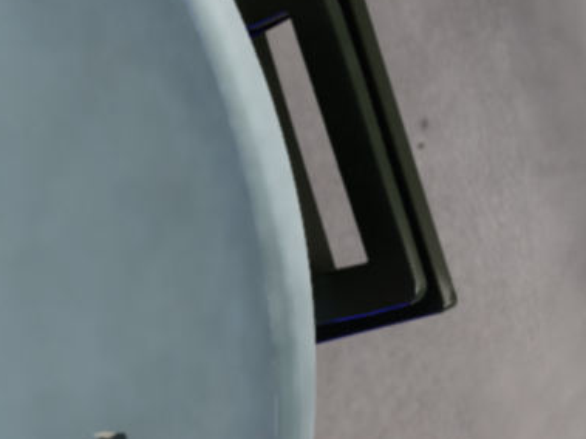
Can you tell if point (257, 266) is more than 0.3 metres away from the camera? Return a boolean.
False
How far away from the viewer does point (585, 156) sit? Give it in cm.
51.8 centimetres.
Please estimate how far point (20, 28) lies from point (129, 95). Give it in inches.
0.9 inches.
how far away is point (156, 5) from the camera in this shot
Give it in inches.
6.1 inches.
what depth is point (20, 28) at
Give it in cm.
17.3 centimetres.
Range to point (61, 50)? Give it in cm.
17.0 centimetres.
